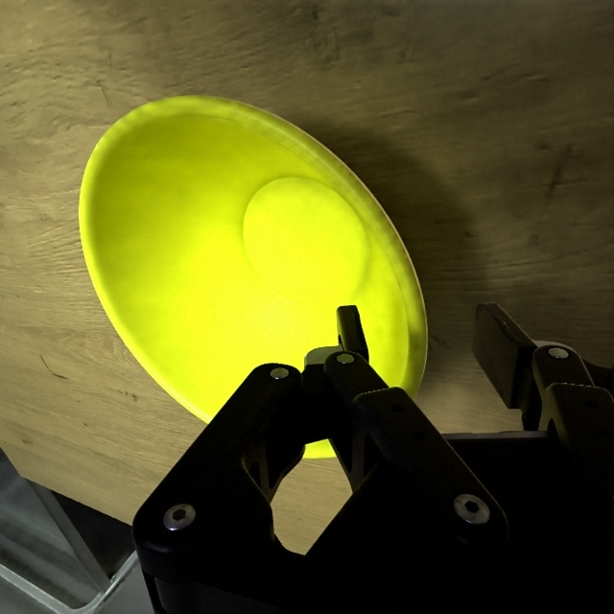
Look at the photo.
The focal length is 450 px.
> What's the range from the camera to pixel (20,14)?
approx. 26.1cm
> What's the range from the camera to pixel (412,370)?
approx. 16.2cm
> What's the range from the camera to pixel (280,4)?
approx. 19.3cm
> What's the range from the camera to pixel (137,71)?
approx. 24.3cm
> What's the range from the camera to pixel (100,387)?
approx. 45.2cm
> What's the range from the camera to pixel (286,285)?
approx. 26.5cm
